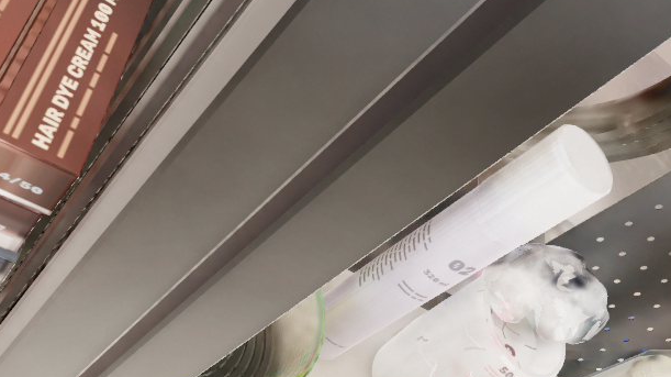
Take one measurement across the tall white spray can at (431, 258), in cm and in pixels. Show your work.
True size ~ 4.6 cm
Endpoints: (413, 230), (451, 287)
Apparent size = sqrt((451 - 413)**2 + (287 - 230)**2) = 69 px
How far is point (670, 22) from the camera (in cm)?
13.0
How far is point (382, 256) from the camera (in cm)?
53.6
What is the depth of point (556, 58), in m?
0.137
